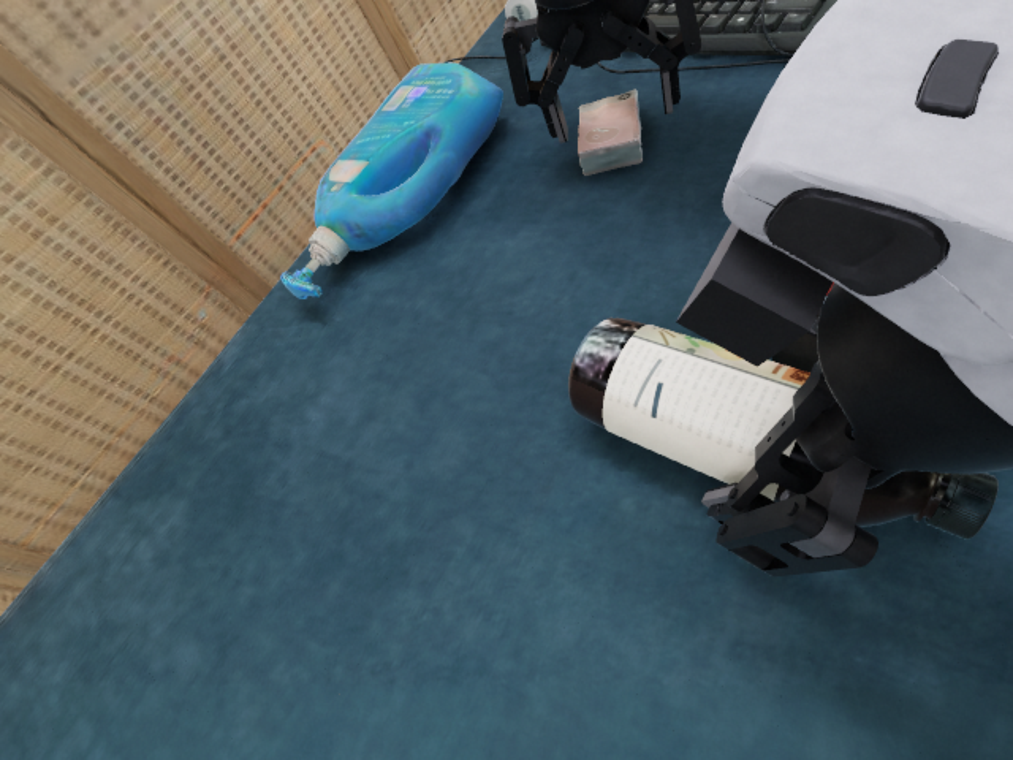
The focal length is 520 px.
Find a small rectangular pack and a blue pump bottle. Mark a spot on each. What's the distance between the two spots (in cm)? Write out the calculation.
Small rectangular pack: pixel (611, 122), depth ≈ 45.8 cm
Blue pump bottle: pixel (432, 114), depth ≈ 49.9 cm
Gap across the image ≈ 16.6 cm
Depth gap = 49.9 − 45.8 = 4.1 cm
Total distance = √(gap across the image² + depth gap²) = √(16.6² + 4.1²) = 17.1 cm
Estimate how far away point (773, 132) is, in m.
0.109
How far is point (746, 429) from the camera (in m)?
0.245
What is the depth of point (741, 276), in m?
0.123
